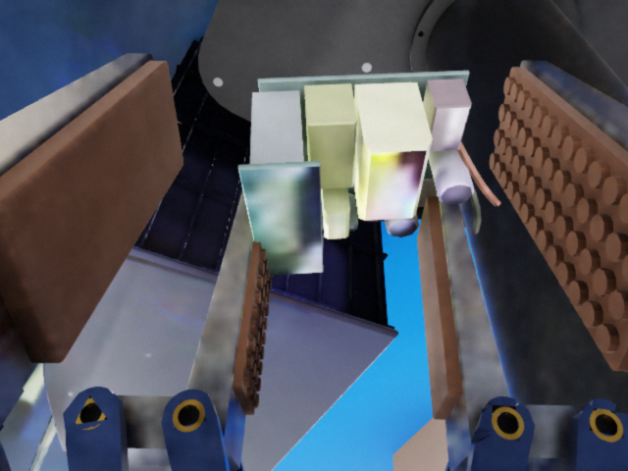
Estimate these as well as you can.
the point at (308, 406) camera range:
0.80 m.
the point at (2, 26) range from camera:
1.00 m.
nearest to cam (the point at (425, 350)|the point at (528, 112)):
The point at (528, 112).
closer to camera (the point at (156, 101) vs the point at (437, 234)):
The point at (156, 101).
